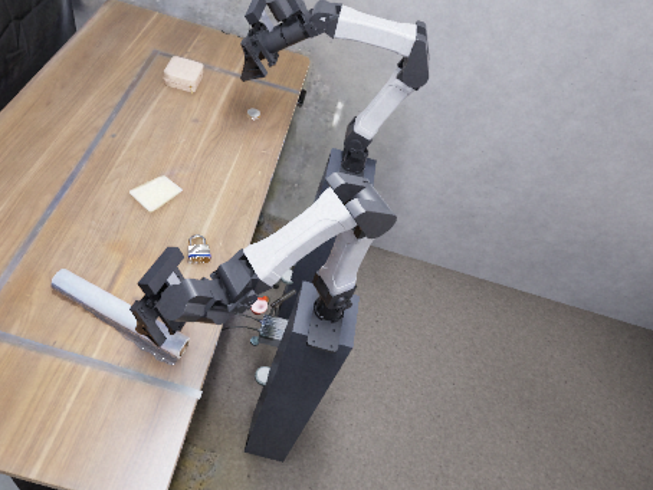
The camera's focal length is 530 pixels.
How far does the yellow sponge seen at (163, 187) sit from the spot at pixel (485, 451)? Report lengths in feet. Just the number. 5.1
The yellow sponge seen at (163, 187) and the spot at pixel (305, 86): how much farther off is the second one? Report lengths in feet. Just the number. 2.1
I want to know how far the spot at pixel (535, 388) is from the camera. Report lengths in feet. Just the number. 7.6
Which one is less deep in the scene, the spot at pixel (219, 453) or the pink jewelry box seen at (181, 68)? pink jewelry box seen at (181, 68)
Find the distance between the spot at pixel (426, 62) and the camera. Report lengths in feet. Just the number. 4.0
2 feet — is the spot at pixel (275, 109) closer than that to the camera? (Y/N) N.
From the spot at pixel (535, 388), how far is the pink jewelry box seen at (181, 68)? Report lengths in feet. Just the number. 6.2
